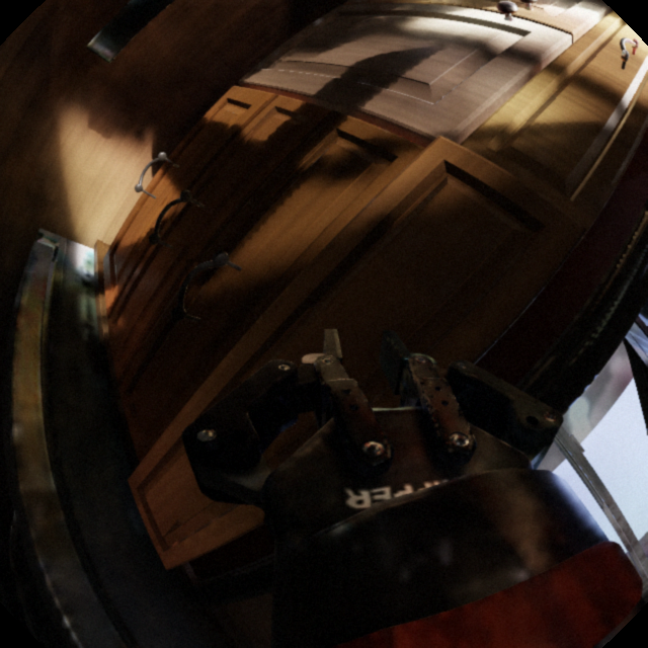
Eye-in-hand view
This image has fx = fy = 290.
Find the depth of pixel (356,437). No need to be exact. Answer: 7 cm
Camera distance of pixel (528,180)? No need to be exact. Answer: 18 cm
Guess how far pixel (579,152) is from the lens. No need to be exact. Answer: 16 cm
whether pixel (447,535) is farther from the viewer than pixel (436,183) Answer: No
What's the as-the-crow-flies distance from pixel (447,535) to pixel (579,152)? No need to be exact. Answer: 30 cm
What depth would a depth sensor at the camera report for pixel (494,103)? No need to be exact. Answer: 21 cm
